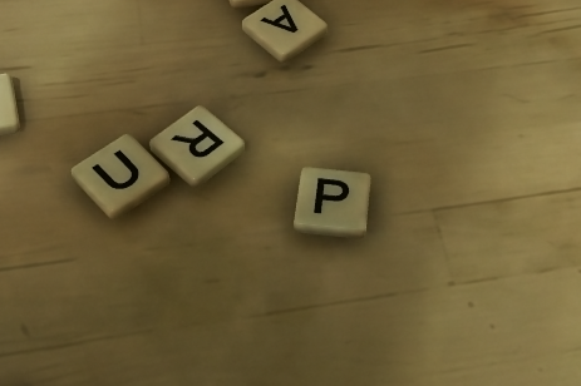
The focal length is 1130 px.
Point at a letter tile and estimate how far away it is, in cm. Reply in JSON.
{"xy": [285, 39], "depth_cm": 33.6}
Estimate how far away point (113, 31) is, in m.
0.338
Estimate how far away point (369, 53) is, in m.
0.342
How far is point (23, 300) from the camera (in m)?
0.278
